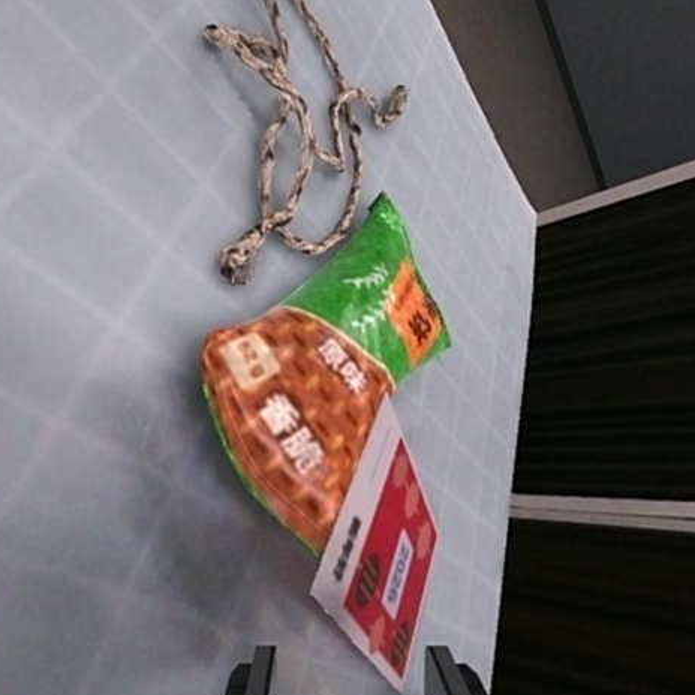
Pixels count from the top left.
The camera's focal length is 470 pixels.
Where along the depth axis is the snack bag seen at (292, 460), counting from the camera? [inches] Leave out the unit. 6.6
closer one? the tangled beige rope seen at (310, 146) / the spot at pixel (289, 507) spot at pixel (289, 507)
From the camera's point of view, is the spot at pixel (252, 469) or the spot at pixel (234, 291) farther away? spot at pixel (234, 291)
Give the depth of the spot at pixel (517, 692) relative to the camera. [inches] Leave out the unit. 19.4
